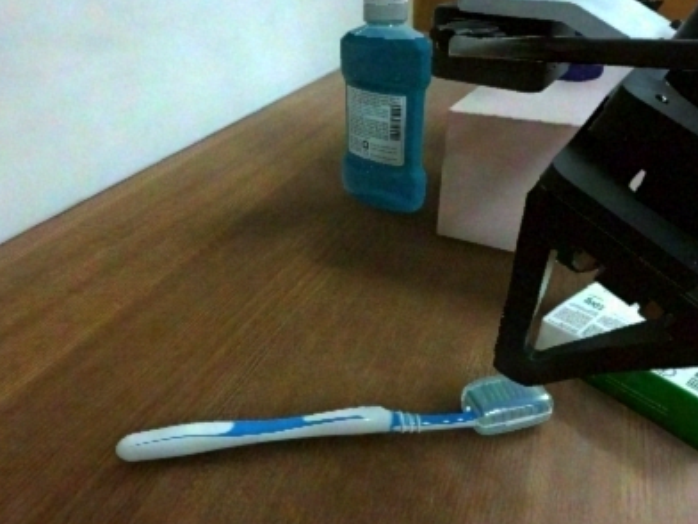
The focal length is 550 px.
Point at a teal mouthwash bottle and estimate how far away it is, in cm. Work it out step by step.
Position in the image: (385, 179)
Edges: (386, 24), (386, 209)
Apparent size = 209 - 24 = 185 px
True size ~ 13.5 cm
Distance = focal length * true size / apparent size = 550 * 13.5 / 185 = 40.1 cm
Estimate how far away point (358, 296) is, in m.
0.345
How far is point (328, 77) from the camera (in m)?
0.870
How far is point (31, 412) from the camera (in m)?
0.266
